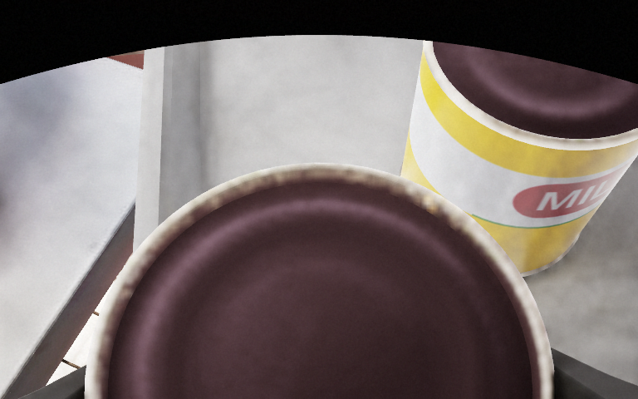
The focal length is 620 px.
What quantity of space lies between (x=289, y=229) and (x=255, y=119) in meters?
0.166

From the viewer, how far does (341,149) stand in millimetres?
265

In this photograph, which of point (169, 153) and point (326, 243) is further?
point (169, 153)

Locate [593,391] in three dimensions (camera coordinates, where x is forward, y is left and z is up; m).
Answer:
(0.088, -0.039, -0.027)

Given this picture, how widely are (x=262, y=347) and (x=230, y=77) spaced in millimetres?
203

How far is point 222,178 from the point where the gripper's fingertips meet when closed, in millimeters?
140

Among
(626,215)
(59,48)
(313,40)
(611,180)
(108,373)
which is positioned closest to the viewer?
(59,48)

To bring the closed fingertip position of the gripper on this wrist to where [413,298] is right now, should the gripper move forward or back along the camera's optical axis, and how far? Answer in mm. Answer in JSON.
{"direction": "back", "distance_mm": 24}

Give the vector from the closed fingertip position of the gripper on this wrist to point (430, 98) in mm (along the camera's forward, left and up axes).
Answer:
(52, -33, 64)

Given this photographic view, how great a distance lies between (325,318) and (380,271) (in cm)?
1.4

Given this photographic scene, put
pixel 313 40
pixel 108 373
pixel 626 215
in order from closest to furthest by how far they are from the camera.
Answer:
pixel 108 373 → pixel 626 215 → pixel 313 40

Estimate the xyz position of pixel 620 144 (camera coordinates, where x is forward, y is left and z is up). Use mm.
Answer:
(161, -78, 14)

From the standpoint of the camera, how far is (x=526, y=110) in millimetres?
167

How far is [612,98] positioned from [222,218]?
0.116 metres

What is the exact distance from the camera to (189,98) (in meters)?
0.272

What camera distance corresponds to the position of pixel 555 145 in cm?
16.0

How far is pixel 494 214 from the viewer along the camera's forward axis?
0.197 m

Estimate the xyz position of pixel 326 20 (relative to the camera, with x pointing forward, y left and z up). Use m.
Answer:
(0.018, 0.000, 0.005)

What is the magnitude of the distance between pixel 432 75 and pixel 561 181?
0.047 meters

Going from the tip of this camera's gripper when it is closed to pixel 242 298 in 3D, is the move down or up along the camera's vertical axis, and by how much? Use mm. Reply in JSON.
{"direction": "up", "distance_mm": 17}

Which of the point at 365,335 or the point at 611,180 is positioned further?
the point at 611,180

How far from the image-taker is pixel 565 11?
0.018 m

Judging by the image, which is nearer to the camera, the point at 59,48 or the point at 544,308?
the point at 59,48

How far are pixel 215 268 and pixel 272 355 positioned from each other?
0.019 m

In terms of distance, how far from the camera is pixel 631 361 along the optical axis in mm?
217

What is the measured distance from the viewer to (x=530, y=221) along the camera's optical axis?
196 millimetres

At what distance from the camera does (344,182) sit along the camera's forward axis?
12.1 cm
